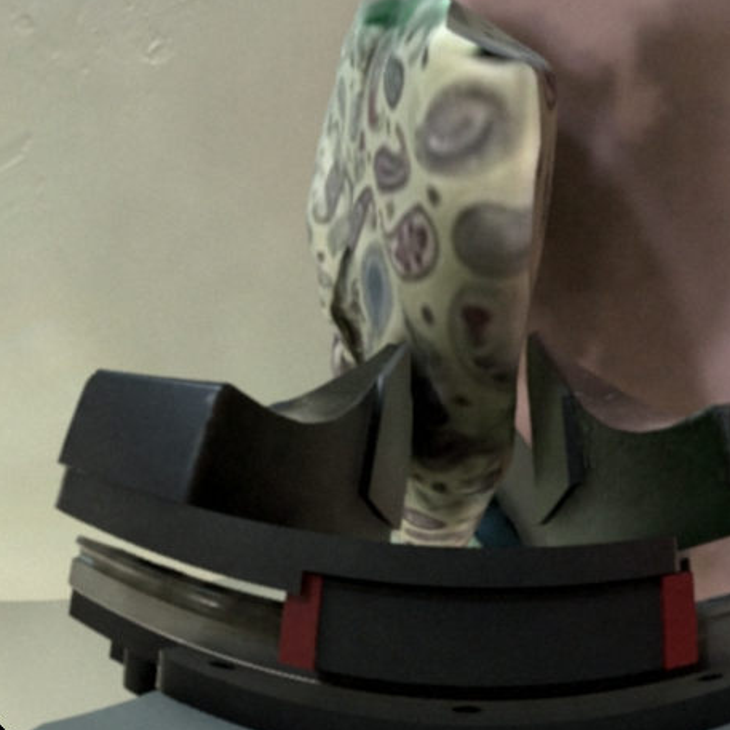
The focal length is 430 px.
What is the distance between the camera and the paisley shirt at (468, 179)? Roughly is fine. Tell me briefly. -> Its depth is about 7 cm.
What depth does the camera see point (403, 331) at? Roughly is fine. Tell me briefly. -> About 12 cm.
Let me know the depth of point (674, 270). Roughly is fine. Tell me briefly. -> Somewhere near 11 cm.
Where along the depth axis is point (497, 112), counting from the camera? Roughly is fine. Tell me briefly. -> Close to 6 cm.
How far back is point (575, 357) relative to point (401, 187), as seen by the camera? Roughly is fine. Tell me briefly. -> Approximately 10 cm.
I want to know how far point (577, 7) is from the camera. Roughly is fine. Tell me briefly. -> Roughly 10 cm.
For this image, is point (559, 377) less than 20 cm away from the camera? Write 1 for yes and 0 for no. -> 1
